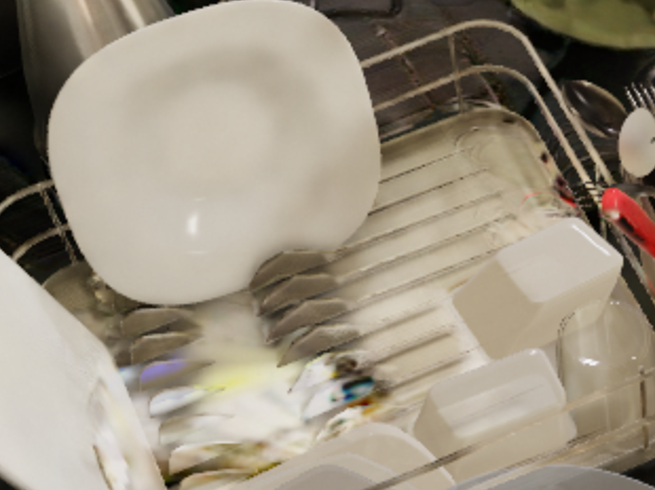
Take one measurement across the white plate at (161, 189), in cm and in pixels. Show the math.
True span ≈ 22.6 cm
Opposite edges: (61, 201), (369, 99)
Apparent span = sqrt((369 - 61)^2 + (201 - 99)^2) = 324 px
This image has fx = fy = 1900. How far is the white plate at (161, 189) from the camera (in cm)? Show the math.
Depth = focal length * true span / apparent span = 1900 * 22.6 / 324 = 132.5 cm
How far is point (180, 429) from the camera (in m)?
1.308
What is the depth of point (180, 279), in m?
1.374
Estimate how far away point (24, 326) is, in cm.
119.9
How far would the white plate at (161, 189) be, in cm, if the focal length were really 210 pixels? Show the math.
Depth = focal length * true span / apparent span = 210 * 22.6 / 324 = 14.6 cm
